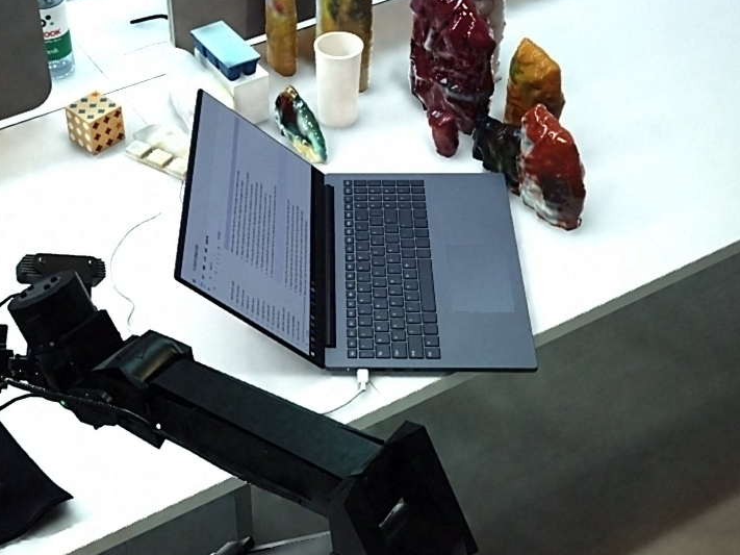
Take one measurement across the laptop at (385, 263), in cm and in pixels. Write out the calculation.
Physical span: about 41.9 cm
Opposite edges: (182, 206), (527, 303)
Apparent span = sqrt((527 - 182)^2 + (303 - 206)^2) = 358 px
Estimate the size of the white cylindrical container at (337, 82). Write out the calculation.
Physical span: about 13.1 cm
Opposite edges: (338, 32), (338, 127)
Apparent span = 127 - 32 = 95 px
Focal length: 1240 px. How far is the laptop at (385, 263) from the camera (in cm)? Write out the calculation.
Distance from the camera = focal length * physical span / apparent span = 1240 * 41.9 / 358 = 145.1 cm
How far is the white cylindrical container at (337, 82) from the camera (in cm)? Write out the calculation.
Distance from the camera = focal length * physical span / apparent span = 1240 * 13.1 / 95 = 171.0 cm
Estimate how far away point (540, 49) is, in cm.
161.0
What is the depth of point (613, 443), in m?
2.259
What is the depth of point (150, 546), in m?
1.910
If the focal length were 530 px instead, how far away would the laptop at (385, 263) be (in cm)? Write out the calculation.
Distance from the camera = focal length * physical span / apparent span = 530 * 41.9 / 358 = 62.0 cm
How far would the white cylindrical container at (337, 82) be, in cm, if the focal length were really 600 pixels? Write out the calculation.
Distance from the camera = focal length * physical span / apparent span = 600 * 13.1 / 95 = 82.7 cm
